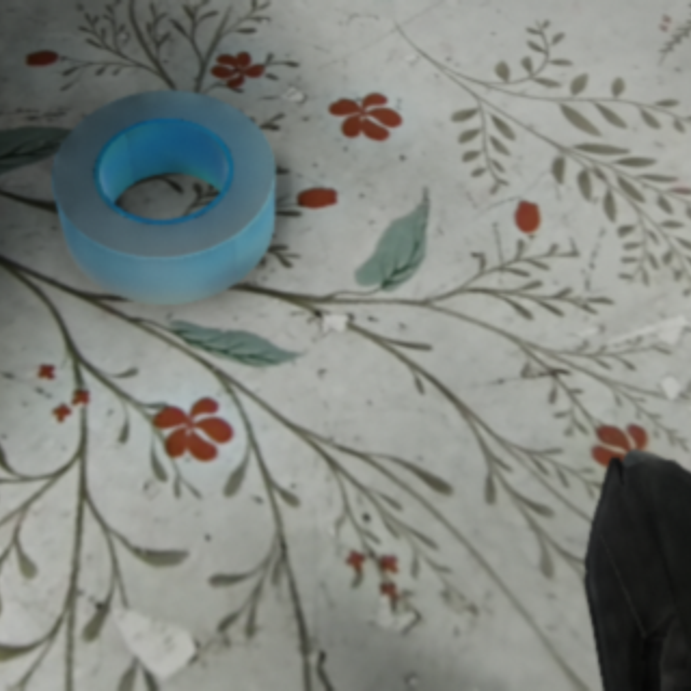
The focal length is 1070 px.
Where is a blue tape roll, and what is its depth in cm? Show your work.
Pixel: (178, 247)
Edges: (53, 197), (273, 197)
Size in pixels = 273 − 53 = 220 px
True size ≈ 4.7 cm
Distance from the camera = focal length × true size ÷ size in pixels = 1070 × 4.7 ÷ 220 = 22.9 cm
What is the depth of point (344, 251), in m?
0.244
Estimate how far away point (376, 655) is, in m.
0.195
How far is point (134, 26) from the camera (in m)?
0.282
